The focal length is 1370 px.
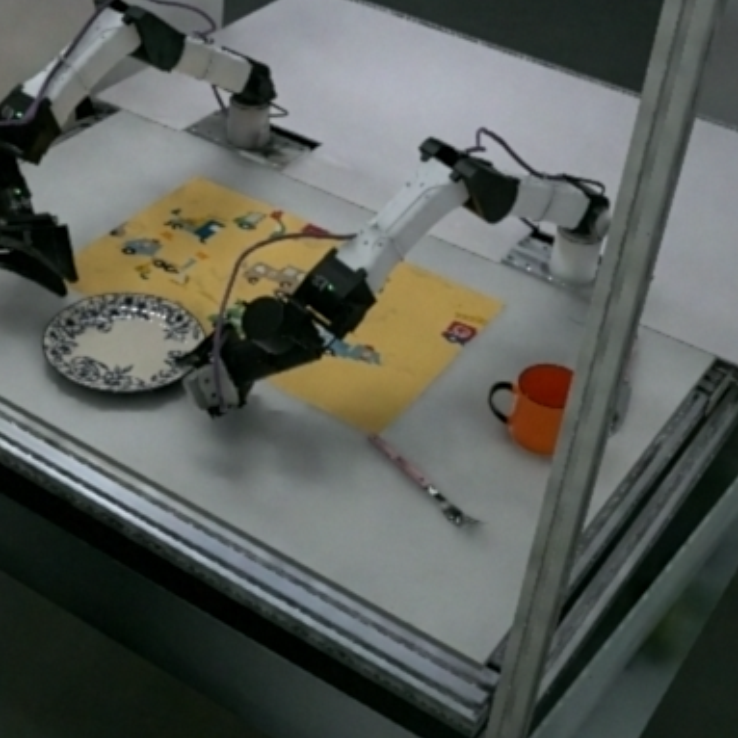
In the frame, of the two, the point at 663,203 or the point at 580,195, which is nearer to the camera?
the point at 663,203

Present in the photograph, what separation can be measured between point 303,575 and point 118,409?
1.154 ft

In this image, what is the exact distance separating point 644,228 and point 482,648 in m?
0.712

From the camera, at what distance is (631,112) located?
2.525 m

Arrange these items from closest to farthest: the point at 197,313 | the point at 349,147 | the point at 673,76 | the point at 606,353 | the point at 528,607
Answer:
the point at 673,76, the point at 606,353, the point at 528,607, the point at 197,313, the point at 349,147

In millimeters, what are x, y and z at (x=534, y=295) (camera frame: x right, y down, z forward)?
(245, -109, 2033)

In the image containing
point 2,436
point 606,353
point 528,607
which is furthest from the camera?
point 2,436

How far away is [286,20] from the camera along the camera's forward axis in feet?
8.866

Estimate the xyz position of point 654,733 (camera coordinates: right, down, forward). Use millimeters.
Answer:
(488, 624, 2378)

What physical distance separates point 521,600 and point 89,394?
0.799 m

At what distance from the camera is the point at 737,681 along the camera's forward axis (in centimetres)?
248.7

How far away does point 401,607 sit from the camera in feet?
5.013

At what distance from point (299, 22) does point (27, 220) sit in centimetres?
107.4

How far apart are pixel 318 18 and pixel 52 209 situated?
0.872 meters

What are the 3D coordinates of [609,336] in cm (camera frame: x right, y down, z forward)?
(16.8, -2.3, 96.5)

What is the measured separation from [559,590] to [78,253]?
43.66 inches

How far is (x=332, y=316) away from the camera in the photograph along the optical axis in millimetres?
1664

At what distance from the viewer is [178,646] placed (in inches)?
62.00

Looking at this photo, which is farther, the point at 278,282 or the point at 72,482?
the point at 278,282

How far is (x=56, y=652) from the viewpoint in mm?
2375

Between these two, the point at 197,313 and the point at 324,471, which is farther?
the point at 197,313

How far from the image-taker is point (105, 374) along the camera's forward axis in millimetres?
1781

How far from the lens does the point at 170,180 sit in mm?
2190
